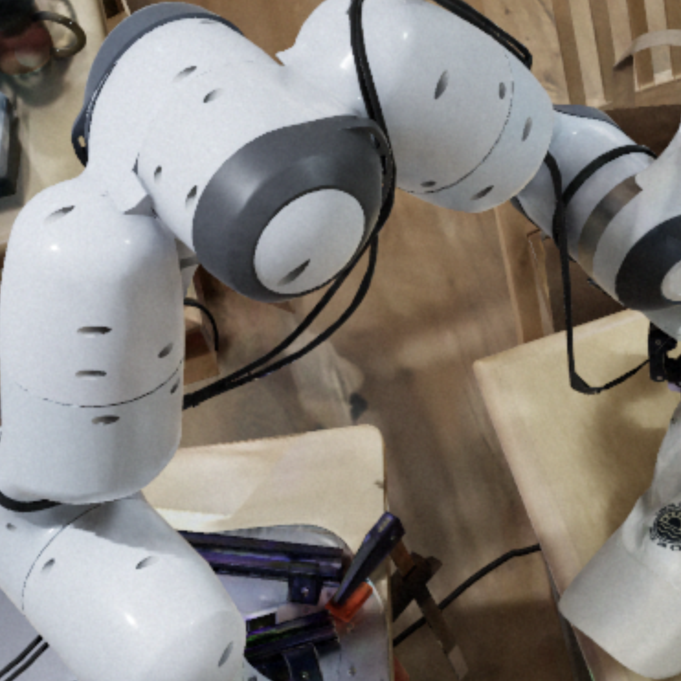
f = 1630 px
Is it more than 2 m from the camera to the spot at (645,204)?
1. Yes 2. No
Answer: 2. No
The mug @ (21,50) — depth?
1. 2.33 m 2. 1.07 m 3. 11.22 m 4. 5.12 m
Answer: 1. 2.33 m
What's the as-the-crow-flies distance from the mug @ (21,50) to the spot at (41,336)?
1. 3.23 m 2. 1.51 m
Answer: 2. 1.51 m
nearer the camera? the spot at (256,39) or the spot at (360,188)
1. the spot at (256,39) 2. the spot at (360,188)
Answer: 2. the spot at (360,188)
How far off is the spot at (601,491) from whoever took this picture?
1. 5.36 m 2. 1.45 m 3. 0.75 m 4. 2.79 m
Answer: 2. 1.45 m
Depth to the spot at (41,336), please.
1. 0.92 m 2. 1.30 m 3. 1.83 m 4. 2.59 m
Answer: 1. 0.92 m
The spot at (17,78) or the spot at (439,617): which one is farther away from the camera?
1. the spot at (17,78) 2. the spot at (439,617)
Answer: 1. the spot at (17,78)
